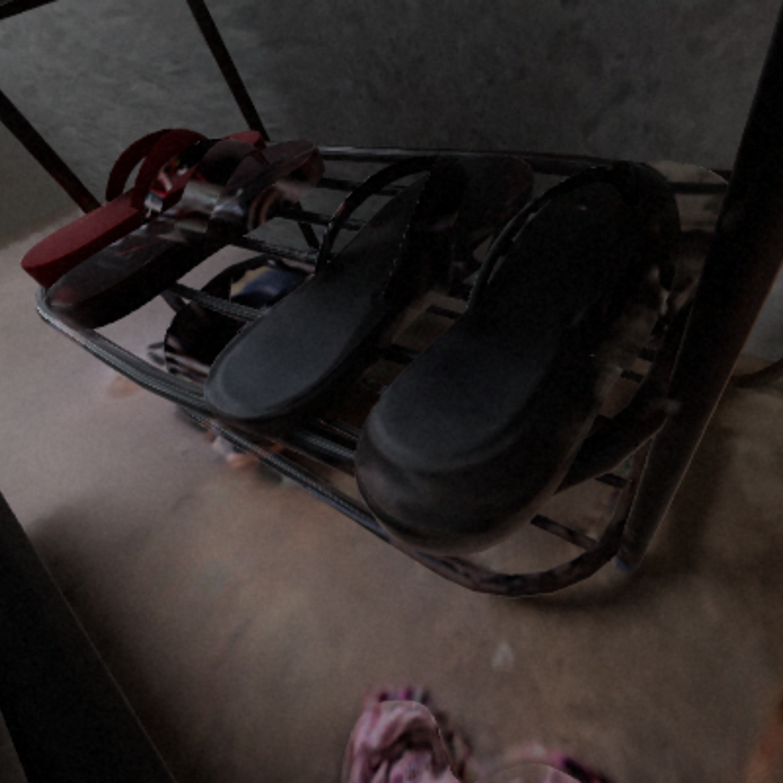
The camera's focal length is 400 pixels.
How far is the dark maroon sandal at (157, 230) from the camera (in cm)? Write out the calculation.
Physical size ≈ 26.0 cm
Edges: (47, 305), (295, 138)
Size in pixels = √((295 - 47)² + (305 - 138)²) = 299 px
Distance from the camera = focal length · physical size / size in pixels = 400 · 26.0 / 299 = 34.8 cm
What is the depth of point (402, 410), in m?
0.16
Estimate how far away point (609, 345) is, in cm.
15.6
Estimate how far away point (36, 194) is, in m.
1.17
